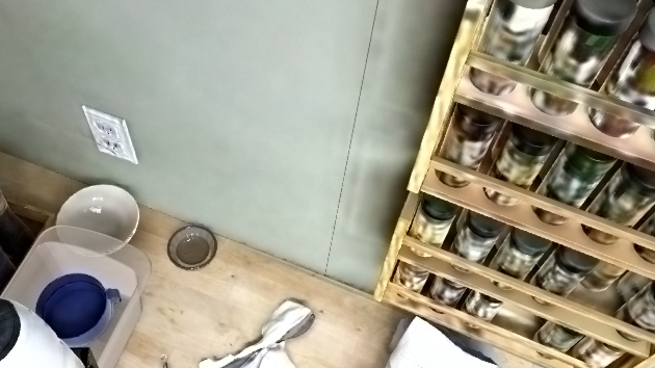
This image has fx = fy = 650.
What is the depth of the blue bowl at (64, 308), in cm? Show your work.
Physical size: about 11.5 cm
Opposite edges: (43, 290), (106, 325)
Apparent size = sqrt((106 - 43)^2 + (325 - 290)^2) = 72 px
Depth = focal length * physical size / apparent size = 650 * 11.5 / 72 = 103.8 cm
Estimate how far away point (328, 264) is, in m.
1.091
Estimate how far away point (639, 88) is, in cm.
45.5
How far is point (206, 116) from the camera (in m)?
0.870
